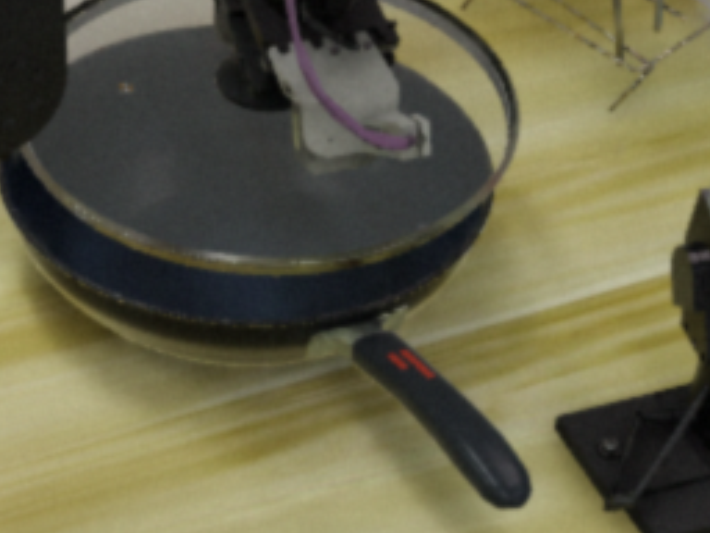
Relative to the camera, the spot at (675, 370) sits at a depth of 1.4 meters.
Of the spot at (9, 442) and the spot at (54, 45), nearest the camera position is the spot at (54, 45).
Along the optical axis, the spot at (478, 6) is offset behind the spot at (248, 367) by 0.3 meters.
The spot at (167, 509) is at a depth of 1.3 meters.
Relative to the camera, the spot at (56, 359) sits at a depth of 1.4 meters.
